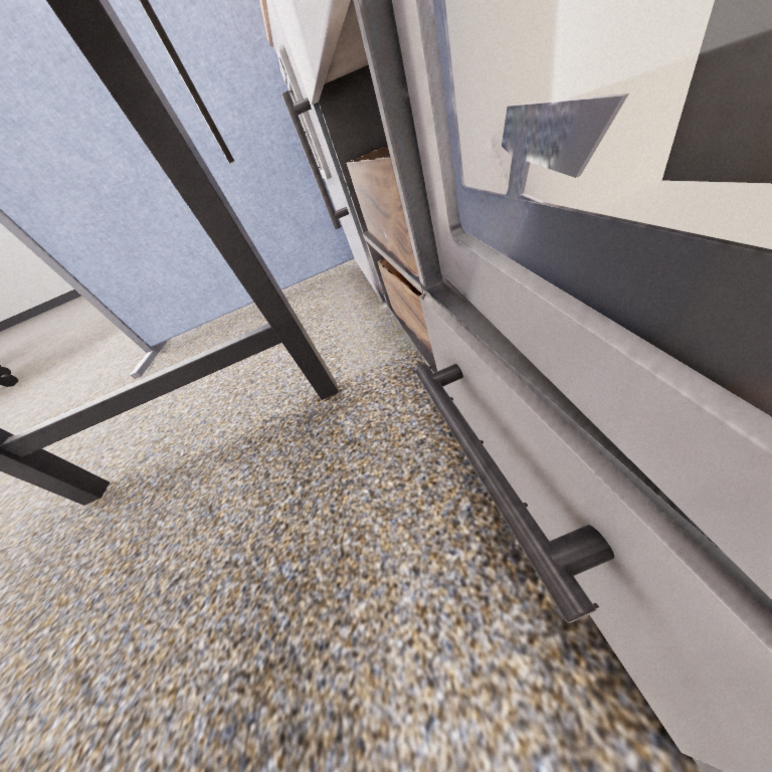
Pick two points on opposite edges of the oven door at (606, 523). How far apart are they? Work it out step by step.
Real size ≈ 6.3 cm
Endpoints: (541, 581), (642, 492)
Size in pixels = √((642 - 541)² + (581 - 492)²) = 135 px
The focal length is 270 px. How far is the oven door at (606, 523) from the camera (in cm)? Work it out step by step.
Depth = focal length · real size / size in pixels = 270 · 6.3 / 135 = 12.6 cm
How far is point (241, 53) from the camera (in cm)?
63.5
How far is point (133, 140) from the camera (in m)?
0.671
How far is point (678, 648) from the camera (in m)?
0.115
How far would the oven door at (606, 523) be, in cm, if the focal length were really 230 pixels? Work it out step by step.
Depth = focal length · real size / size in pixels = 230 · 6.3 / 135 = 10.7 cm
